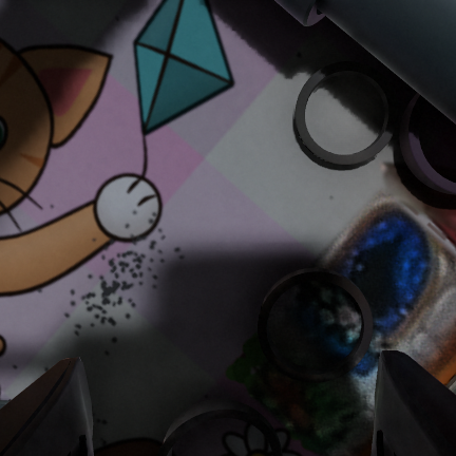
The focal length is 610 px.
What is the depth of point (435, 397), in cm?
8.1
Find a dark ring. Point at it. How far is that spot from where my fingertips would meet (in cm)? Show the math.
Where the fingertips would meet: at (227, 389), depth ≈ 9.9 cm
Dark ring: at (337, 367), depth ≈ 13.7 cm
Ahead = object depth − fingertip depth = 13.7 − 9.9 = 3.8 cm
Right of the fingertips ≈ 2.4 cm
Down from the fingertips ≈ 0.5 cm
Straight-line distance = √(ahead² + right² + down²) = √(3.8² + 2.4² + 0.5²) = 4.5 cm
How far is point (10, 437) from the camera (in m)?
0.072
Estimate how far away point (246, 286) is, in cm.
14.0
